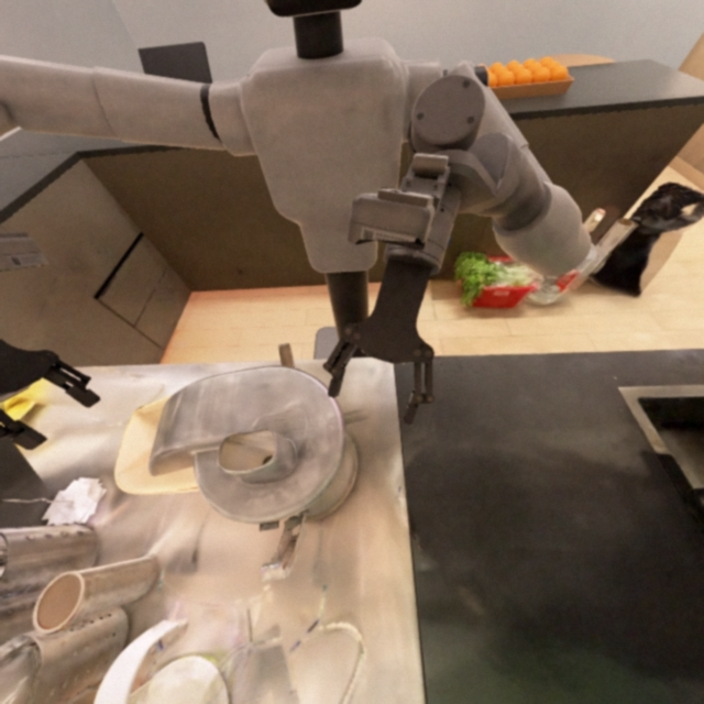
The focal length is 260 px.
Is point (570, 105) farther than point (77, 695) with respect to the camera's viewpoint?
Yes

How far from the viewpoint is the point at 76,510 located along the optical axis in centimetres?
52.1

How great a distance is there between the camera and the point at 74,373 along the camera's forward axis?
1.026ft

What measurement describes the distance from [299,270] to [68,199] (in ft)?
3.882

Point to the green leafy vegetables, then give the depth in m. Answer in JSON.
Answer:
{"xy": [510, 272], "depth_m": 1.602}

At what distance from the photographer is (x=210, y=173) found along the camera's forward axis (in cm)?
135.1

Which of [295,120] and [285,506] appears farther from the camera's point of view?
[295,120]

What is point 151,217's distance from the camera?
61.19 inches

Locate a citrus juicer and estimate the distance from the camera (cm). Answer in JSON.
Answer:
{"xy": [113, 681], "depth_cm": 30.3}

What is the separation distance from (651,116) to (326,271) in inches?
67.47

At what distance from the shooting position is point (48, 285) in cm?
114.1

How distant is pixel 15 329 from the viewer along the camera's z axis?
102.8cm

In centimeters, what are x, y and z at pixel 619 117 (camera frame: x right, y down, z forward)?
(120.5, -105.7, 115.4)

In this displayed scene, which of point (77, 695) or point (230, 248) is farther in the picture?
point (230, 248)

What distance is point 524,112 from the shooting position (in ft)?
3.750

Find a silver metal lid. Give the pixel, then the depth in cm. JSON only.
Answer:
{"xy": [297, 429], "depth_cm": 33.5}

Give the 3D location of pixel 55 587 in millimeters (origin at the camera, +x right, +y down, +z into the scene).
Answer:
(-413, 329, 358)

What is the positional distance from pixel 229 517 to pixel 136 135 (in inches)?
24.06

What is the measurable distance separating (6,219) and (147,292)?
663 mm

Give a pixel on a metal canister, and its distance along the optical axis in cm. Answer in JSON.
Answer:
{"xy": [135, 576], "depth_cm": 43.3}

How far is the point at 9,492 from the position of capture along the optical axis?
0.479 metres
